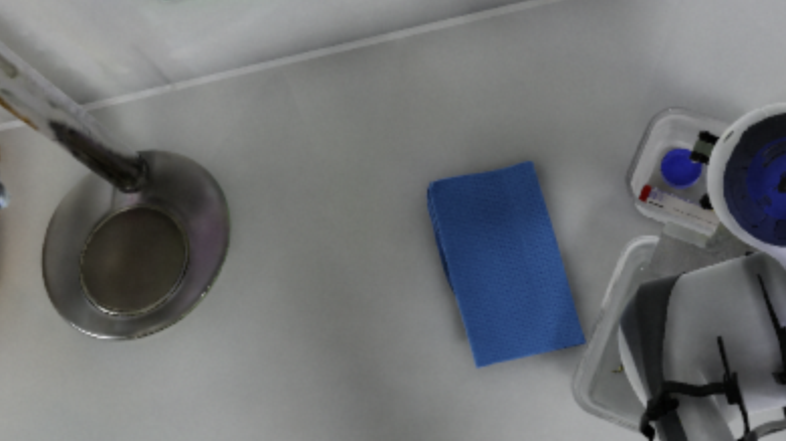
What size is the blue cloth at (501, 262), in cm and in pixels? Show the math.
Actual size ≈ 19.4 cm
Edges: (476, 173), (529, 356)
Size in the image = √((529 − 476)² + (356 − 173)²) = 191 px
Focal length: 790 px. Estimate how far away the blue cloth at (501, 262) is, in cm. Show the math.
Distance from the camera = focal length × actual size ÷ size in the image = 790 × 19.4 ÷ 191 = 80.2 cm
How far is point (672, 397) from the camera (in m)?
0.43
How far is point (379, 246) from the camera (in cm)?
82.4
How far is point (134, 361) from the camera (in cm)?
83.2
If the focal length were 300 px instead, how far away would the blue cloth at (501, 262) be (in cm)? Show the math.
Distance from the camera = focal length × actual size ÷ size in the image = 300 × 19.4 ÷ 191 = 30.5 cm
